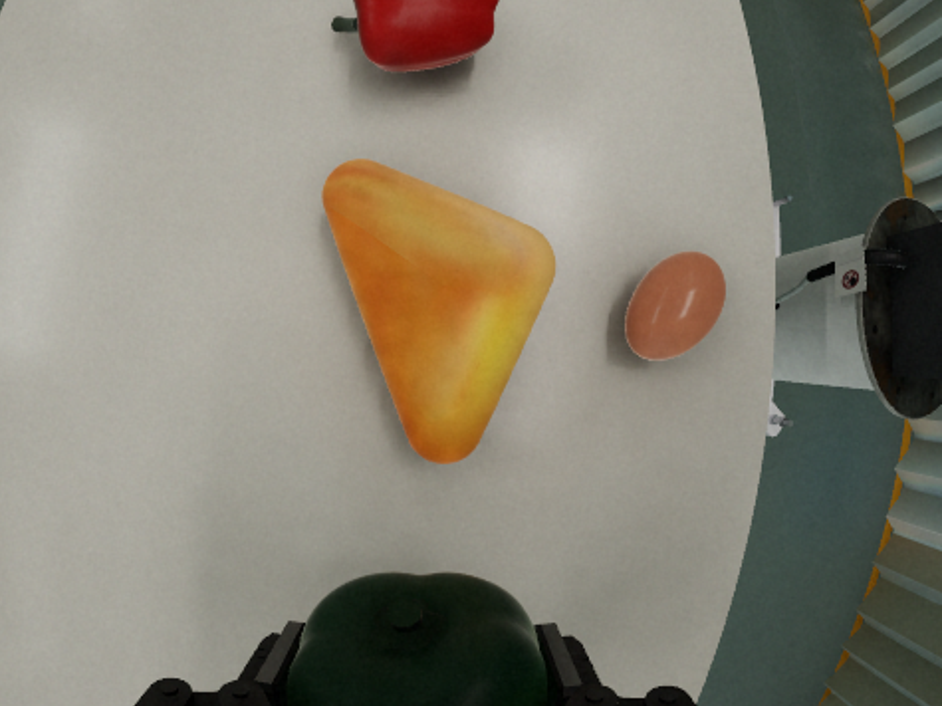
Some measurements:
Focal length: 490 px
where's the brown egg from the tool tip, lateral vertical and depth
Report lengths in m.
Looks like 0.113 metres to the right, 0.111 metres up and 0.054 metres forward.
Tell me how far the end effector's fingertips are from the red bell pepper at (443, 32). Report lengths in m.
Estimated at 0.243 metres.
Robot, is the orange triangular pastry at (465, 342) under 0.2 metres from your finger tips?
yes
